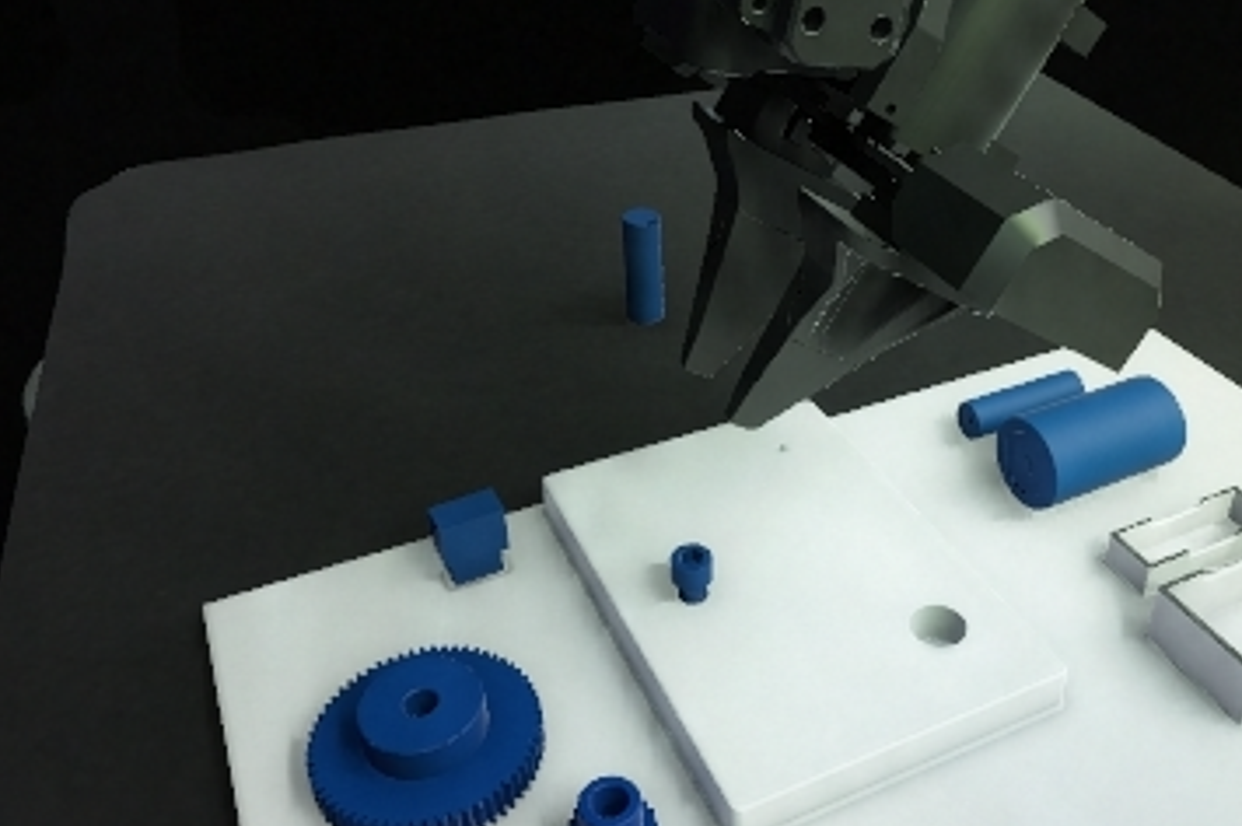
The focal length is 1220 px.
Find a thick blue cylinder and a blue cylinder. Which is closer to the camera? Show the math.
Thick blue cylinder: pixel (1075, 463), depth ≈ 40.4 cm
Blue cylinder: pixel (638, 299), depth ≈ 53.1 cm
Depths: 40.4 < 53.1
Closer to the camera: thick blue cylinder
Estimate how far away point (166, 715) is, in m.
0.354
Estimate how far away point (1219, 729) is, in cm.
34.0
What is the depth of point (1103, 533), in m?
0.410
